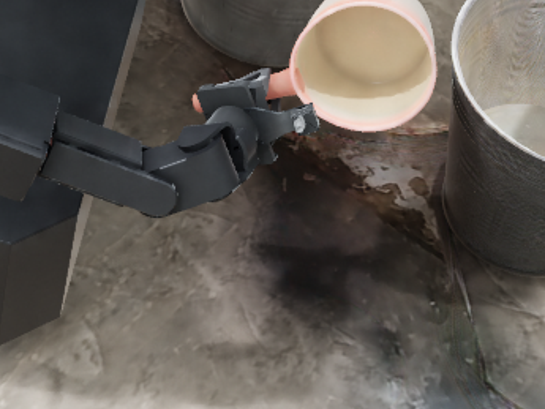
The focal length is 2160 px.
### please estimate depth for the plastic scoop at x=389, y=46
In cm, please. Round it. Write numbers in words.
Two hundred fifty-two centimetres

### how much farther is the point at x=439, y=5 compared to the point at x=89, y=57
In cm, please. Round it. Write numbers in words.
Fifty centimetres

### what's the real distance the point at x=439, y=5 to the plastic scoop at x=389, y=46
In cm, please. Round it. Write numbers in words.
Fifty-four centimetres

